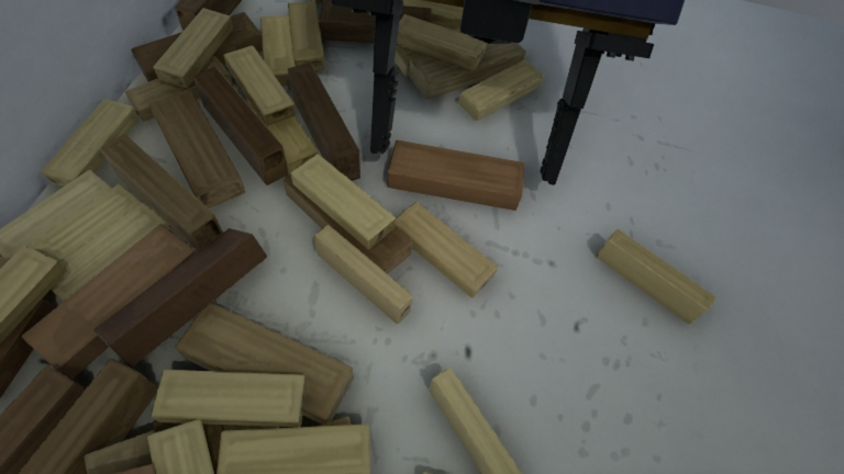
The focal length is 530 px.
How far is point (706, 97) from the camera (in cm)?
32.5
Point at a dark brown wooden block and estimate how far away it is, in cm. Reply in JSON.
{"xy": [210, 281], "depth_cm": 21.4}
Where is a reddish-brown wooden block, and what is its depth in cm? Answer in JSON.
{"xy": [467, 169], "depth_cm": 26.4}
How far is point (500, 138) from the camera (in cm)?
29.4
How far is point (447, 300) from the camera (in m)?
0.24
